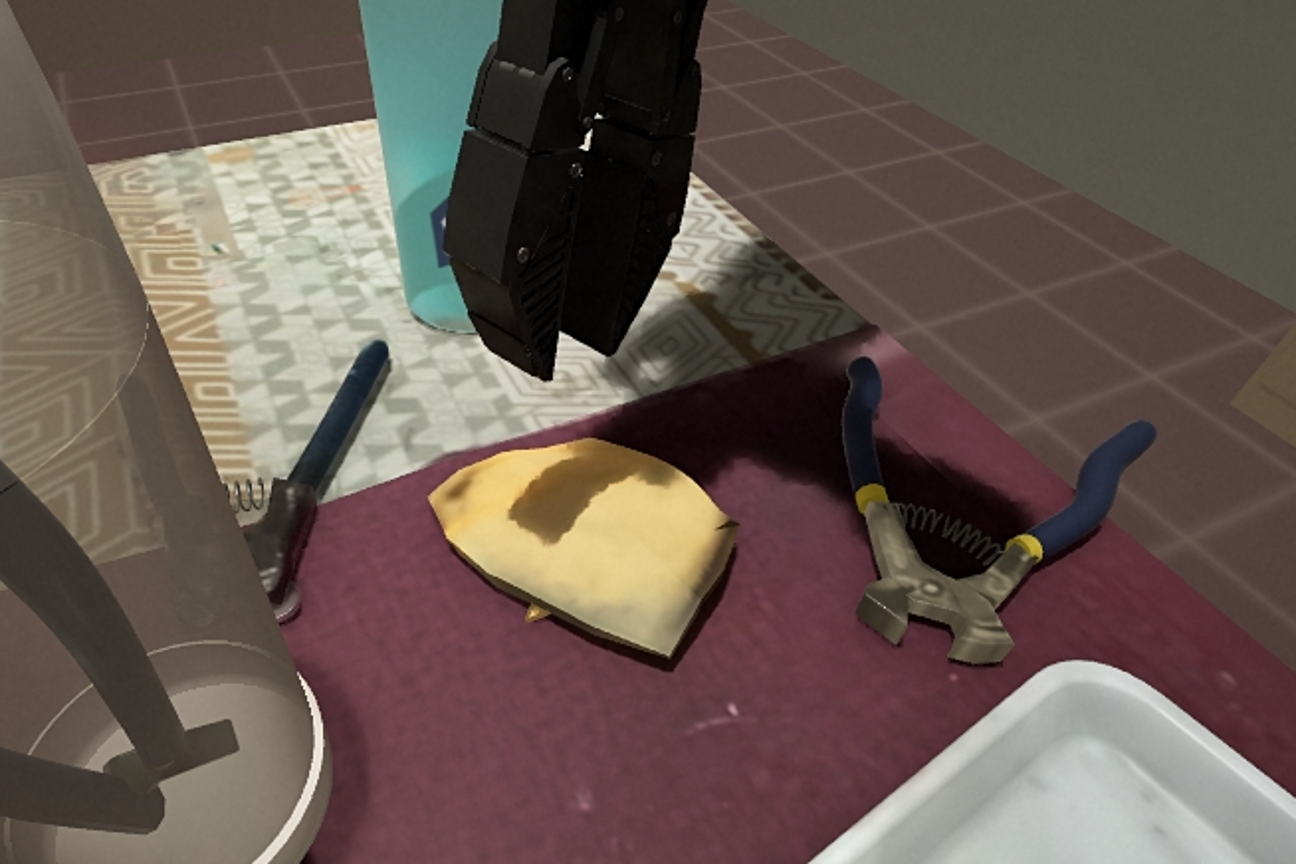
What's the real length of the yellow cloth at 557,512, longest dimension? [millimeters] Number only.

137

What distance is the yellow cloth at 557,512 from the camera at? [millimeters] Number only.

340

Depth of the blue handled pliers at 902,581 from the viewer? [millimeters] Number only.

339

